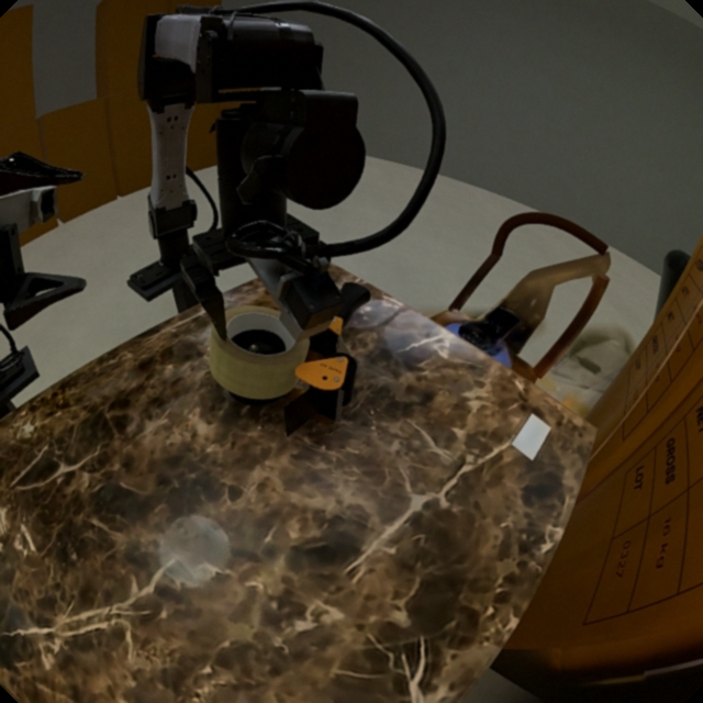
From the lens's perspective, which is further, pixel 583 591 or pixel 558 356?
pixel 558 356

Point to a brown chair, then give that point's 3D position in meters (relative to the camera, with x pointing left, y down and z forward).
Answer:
(537, 298), at (-0.646, -0.185, 1.027)

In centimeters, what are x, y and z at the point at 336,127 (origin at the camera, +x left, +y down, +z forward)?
(0.8, -12.2, 15.4)

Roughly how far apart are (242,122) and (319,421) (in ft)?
0.991

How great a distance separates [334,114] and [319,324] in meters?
0.143

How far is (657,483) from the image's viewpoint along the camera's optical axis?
16.19 inches

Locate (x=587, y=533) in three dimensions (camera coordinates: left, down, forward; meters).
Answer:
(-0.550, 0.424, 0.562)

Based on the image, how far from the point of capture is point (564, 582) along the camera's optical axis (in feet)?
1.602

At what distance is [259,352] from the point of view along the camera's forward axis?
0.365 metres

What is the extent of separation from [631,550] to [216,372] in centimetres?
70.0

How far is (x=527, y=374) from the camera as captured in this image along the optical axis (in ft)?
3.133

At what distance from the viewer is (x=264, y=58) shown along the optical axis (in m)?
0.153

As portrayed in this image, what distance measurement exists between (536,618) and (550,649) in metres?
0.126

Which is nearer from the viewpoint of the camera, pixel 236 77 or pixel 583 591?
pixel 236 77

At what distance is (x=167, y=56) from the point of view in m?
0.225

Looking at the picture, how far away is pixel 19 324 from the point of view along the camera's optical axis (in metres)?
0.171

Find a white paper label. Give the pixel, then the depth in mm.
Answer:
[537, 428], 388 mm

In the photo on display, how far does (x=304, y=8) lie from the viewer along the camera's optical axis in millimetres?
151

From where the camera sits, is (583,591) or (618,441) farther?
(618,441)
